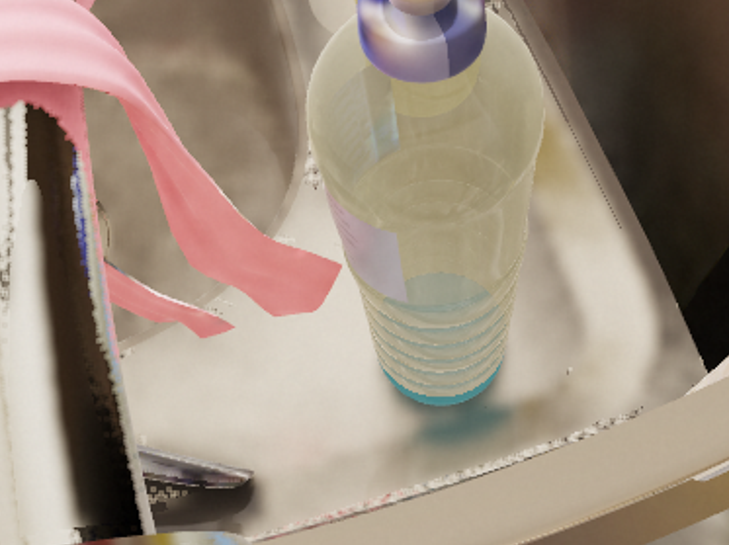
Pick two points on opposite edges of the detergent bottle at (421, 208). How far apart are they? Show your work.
True size ~ 5.3 cm
Opposite edges: (330, 213), (529, 204)
Apparent size = sqrt((529 - 330)**2 + (213 - 204)**2) = 199 px
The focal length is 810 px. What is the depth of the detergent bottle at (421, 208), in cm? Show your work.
Depth = focal length * true size / apparent size = 810 * 5.3 / 199 = 21.6 cm
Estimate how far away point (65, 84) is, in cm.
12.1
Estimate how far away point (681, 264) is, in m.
0.550
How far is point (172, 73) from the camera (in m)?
0.611
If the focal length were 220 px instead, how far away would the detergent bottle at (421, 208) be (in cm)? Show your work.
Depth = focal length * true size / apparent size = 220 * 5.3 / 199 = 5.9 cm
